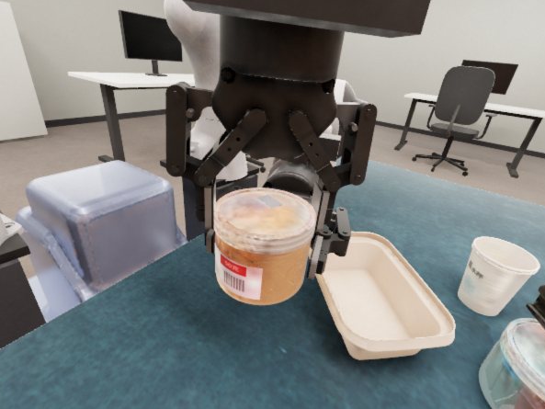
Question: I'd like to know the distance between the white cup at (x=498, y=266) and the spot at (x=234, y=187).
Answer: Roughly 0.336 m

Question: I'd like to know the distance between the spot at (x=347, y=2) and the spot at (x=43, y=296).
Answer: Roughly 0.995 m

Question: I'd like to know the distance between the clear round tub at (x=260, y=289) and the beige food container at (x=374, y=305).
Answer: Roughly 0.229 m

Question: I'd like to know the distance between the spot at (x=521, y=257) and the spot at (x=360, y=338).
Answer: Roughly 0.282 m

Question: I'd like to know the distance between the spot at (x=379, y=345) and the spot at (x=280, y=163).
Answer: Roughly 0.235 m

Question: farther from camera: the clear round tub at (x=260, y=289) or the white cup at (x=498, y=266)?
Answer: The white cup

